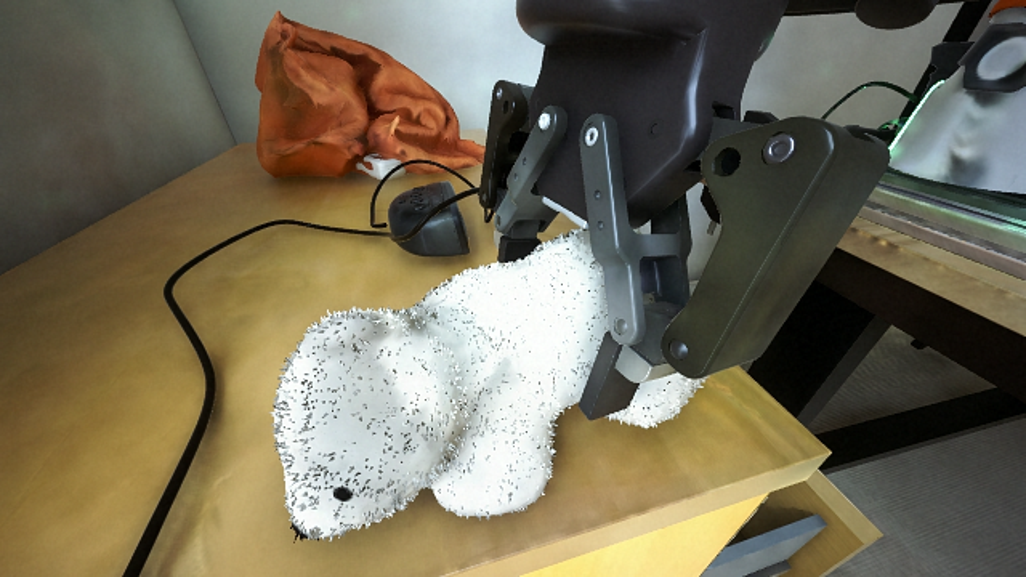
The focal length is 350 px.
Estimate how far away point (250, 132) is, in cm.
74.0
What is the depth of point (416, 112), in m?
0.489
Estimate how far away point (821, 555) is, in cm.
40.2
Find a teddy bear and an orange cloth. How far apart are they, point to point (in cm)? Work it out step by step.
Teddy bear: at (475, 404), depth ≈ 11.6 cm
Orange cloth: at (331, 119), depth ≈ 44.4 cm
Offset in the image plane ≈ 33.9 cm
Depth offset = 44.4 - 11.6 = 32.8 cm
Total distance = √(offset in the image plane² + depth offset²) = √(33.9² + 32.8²) = 47.2 cm
